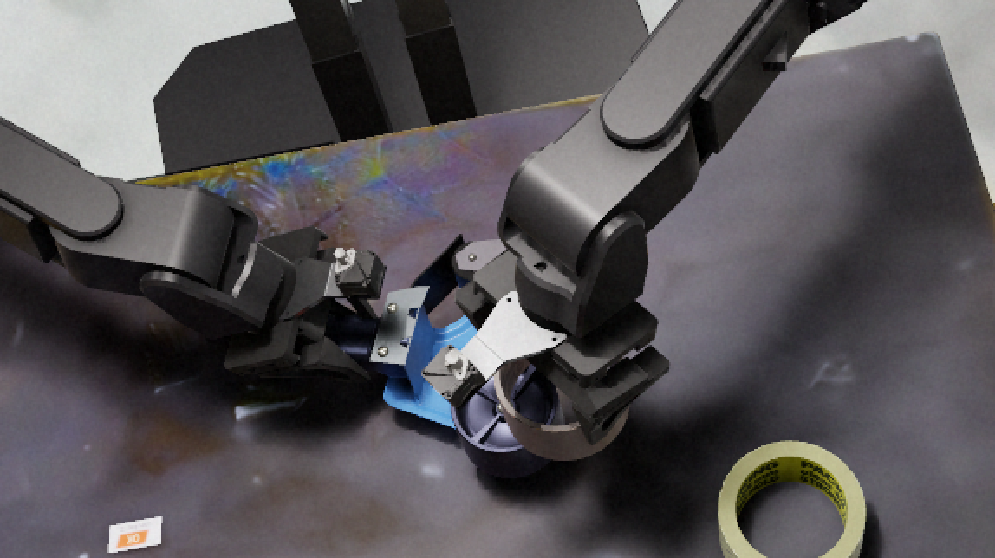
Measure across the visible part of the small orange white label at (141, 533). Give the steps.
Real size ≈ 3.9 cm
Edge pixels: (109, 539), (161, 530)
Size in pixels = √((161 - 109)² + (539 - 530)²) = 53 px
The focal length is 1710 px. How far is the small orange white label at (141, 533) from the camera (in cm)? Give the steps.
Depth = focal length × real size / size in pixels = 1710 × 3.9 / 53 = 125.8 cm
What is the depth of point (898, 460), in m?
1.229
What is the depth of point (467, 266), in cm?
122.8
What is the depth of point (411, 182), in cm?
138.7
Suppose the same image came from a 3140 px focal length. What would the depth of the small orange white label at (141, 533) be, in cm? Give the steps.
Depth = focal length × real size / size in pixels = 3140 × 3.9 / 53 = 231.1 cm
